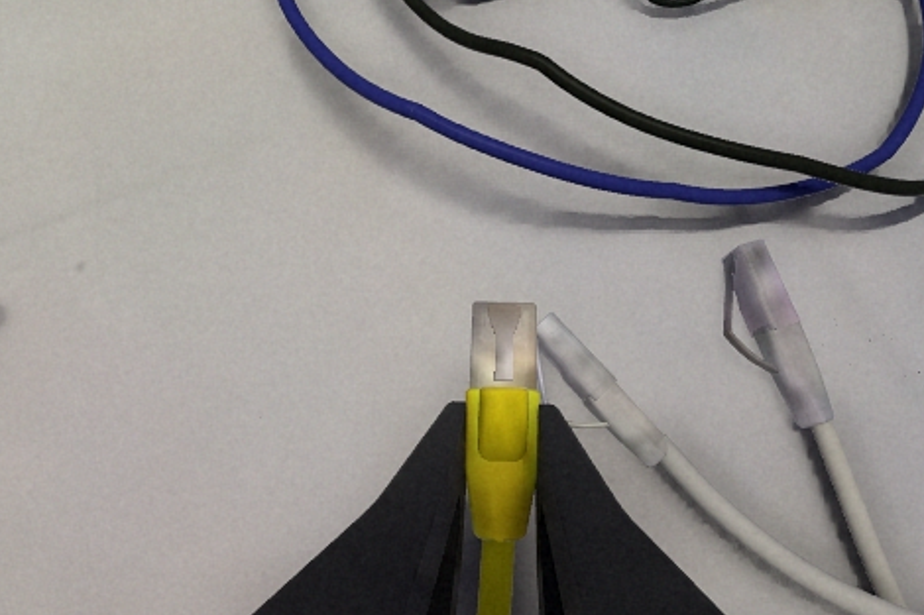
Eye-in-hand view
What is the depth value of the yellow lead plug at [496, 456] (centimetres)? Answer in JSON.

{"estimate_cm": 10.0}

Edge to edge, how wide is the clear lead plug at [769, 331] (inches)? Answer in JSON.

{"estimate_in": 0.6}

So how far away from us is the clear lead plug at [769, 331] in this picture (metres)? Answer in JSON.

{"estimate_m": 0.142}

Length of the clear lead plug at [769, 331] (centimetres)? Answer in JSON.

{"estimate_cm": 4.3}

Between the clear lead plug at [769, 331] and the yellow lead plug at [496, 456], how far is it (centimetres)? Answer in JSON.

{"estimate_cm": 7.7}

